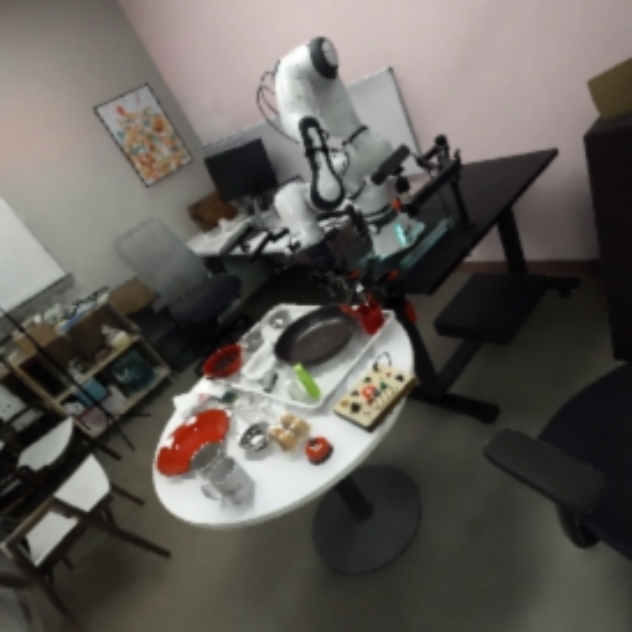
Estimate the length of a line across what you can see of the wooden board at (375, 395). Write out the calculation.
True size ≈ 20.0 cm
Edge pixels: (349, 422), (401, 370)
Apparent size = sqrt((401 - 349)^2 + (422 - 370)^2) = 74 px
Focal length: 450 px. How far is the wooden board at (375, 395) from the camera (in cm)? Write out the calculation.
Distance = focal length * true size / apparent size = 450 * 20.0 / 74 = 121.6 cm
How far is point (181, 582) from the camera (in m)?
1.95
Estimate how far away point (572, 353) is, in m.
2.03
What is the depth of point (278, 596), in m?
1.71
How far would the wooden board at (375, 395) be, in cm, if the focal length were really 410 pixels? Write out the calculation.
Distance = focal length * true size / apparent size = 410 * 20.0 / 74 = 110.8 cm
